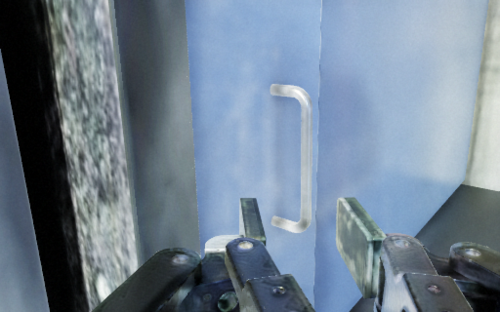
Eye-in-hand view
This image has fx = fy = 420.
### Looking at this frame, how far are the fingertips from the surface at <278, 197>?
156 millimetres.

### Which is closest to the pincers, the surface at <406, 153> or the surface at <333, 99>?
The surface at <333, 99>.

